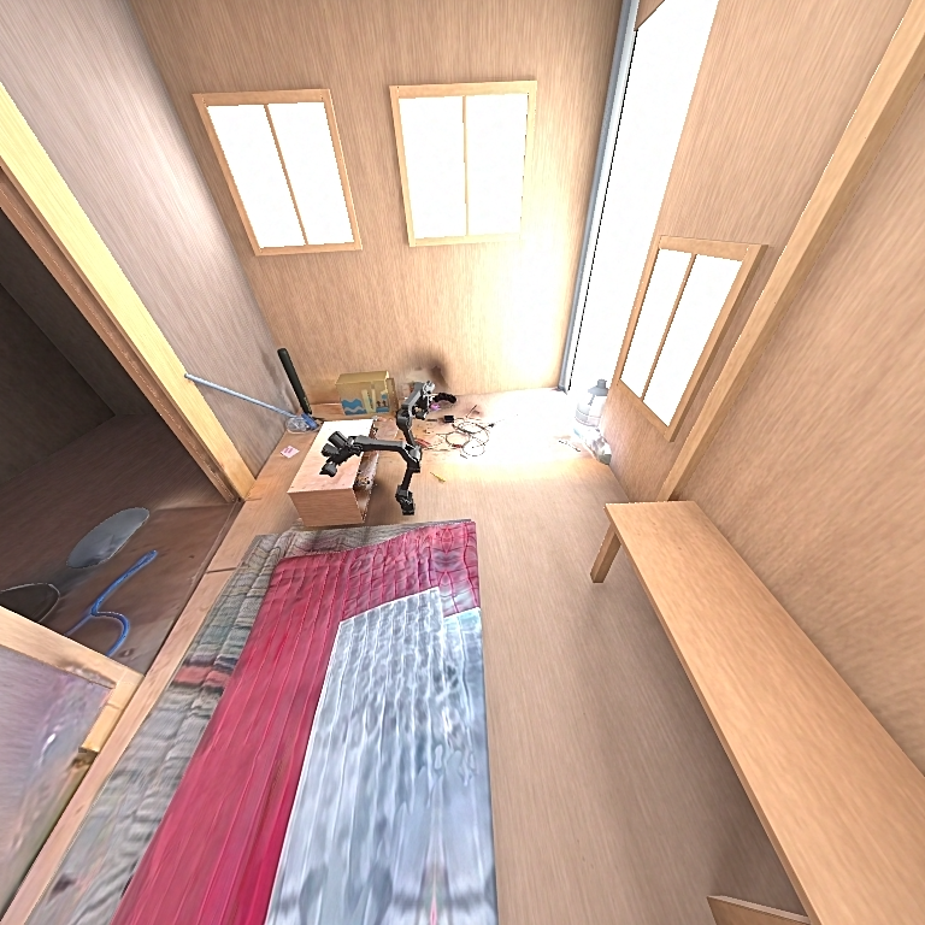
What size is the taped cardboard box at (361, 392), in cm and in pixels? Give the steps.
Physical span ≈ 45.0 cm
Opposite edges: (338, 394), (396, 390)
Apparent span = √((396 - 338)² + (394 - 390)²) = 58 px
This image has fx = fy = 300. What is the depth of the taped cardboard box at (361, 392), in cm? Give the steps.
Distance from the camera = focal length · physical span / apparent span = 300 · 45.0 / 58 = 232.8 cm
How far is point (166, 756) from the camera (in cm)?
94.1
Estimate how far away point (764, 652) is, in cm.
74.0
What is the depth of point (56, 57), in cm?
106.0
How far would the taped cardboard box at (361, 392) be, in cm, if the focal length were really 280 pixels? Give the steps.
Distance from the camera = focal length · physical span / apparent span = 280 · 45.0 / 58 = 217.2 cm
